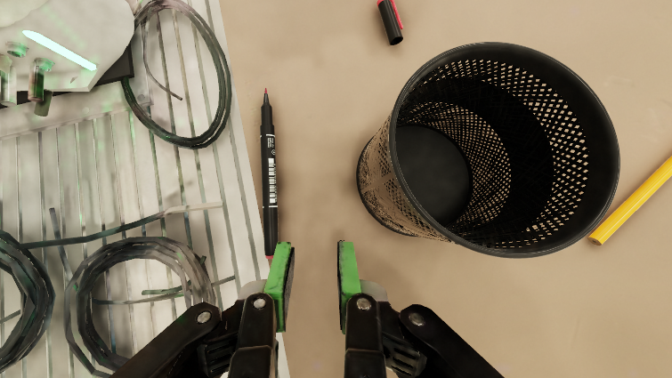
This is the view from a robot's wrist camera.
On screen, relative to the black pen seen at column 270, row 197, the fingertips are lower.
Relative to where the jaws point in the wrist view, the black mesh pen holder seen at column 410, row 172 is 2.9 cm up.
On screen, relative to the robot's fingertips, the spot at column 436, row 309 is lower.
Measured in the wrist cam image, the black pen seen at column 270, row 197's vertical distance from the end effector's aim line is 1.5 cm up.
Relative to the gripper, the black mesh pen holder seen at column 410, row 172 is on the right.
